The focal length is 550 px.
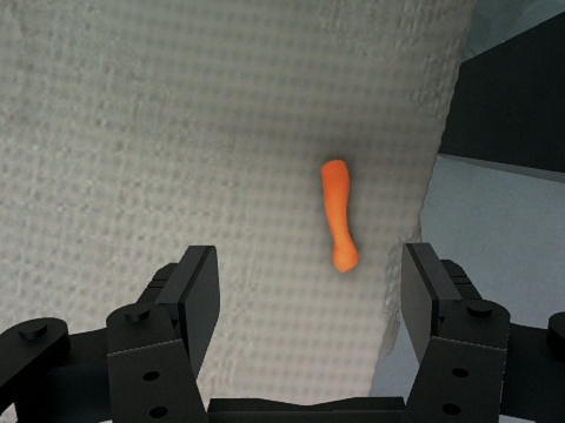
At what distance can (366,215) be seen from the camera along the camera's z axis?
1.168ft

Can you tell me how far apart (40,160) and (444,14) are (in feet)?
0.889

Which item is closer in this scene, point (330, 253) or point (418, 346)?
point (418, 346)

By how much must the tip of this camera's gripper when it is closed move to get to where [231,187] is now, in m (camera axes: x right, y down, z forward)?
(-0.040, -0.035, 0.205)

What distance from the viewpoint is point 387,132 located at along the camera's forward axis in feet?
1.141

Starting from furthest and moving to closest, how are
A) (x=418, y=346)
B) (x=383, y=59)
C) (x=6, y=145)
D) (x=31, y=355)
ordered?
1. (x=6, y=145)
2. (x=383, y=59)
3. (x=418, y=346)
4. (x=31, y=355)

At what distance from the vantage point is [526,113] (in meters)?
0.505

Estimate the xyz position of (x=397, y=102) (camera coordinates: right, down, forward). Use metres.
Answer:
(0.072, -0.068, 0.345)

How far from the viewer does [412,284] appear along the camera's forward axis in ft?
0.456

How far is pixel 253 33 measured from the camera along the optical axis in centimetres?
34.5

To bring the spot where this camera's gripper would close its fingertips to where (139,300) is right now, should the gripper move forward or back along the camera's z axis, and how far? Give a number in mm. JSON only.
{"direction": "back", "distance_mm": 23}

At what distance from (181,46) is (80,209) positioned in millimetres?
124

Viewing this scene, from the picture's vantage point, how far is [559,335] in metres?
0.100

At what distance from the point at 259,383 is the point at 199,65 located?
0.213m

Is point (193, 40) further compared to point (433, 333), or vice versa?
point (193, 40)

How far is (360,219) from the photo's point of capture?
0.356 metres

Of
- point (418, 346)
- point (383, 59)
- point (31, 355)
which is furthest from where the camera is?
point (383, 59)

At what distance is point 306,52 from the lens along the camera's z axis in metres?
0.344

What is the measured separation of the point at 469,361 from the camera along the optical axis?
8.5 cm

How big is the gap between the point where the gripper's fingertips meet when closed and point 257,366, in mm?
238

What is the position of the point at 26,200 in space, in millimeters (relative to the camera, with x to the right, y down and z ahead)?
(-166, -7, 369)

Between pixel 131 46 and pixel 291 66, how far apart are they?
101mm

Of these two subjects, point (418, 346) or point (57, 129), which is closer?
point (418, 346)

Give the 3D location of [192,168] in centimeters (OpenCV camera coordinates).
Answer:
(-5.8, -2.8, 35.9)

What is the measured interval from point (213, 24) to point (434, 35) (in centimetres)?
13.7

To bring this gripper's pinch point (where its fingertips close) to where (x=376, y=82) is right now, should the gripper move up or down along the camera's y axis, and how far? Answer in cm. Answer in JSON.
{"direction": "up", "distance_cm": 10.0}

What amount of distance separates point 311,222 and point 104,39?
173mm
